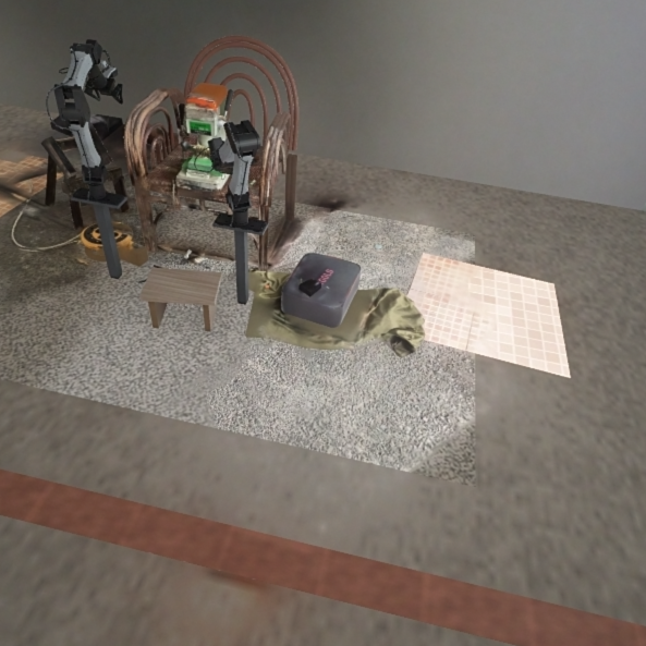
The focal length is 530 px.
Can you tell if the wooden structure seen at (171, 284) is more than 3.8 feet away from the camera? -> yes
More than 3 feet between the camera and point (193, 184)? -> yes
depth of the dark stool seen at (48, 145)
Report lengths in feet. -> The dark stool seen at (48, 145) sits about 8.2 feet away.
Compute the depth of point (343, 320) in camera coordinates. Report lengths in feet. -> Depth: 7.8 feet.
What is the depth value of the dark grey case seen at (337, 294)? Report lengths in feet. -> Looks like 7.5 feet.
